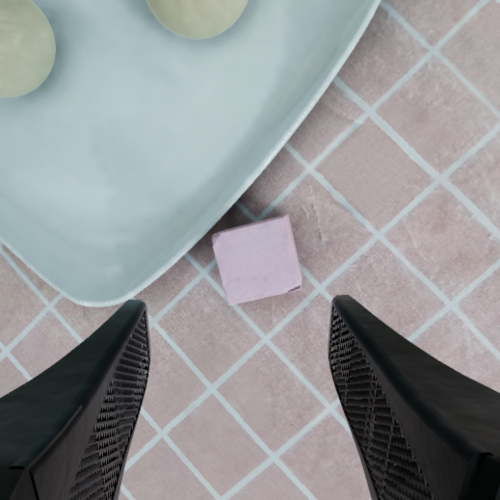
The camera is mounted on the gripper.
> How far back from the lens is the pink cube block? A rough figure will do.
roughly 18 cm
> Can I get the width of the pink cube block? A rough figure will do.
roughly 4 cm
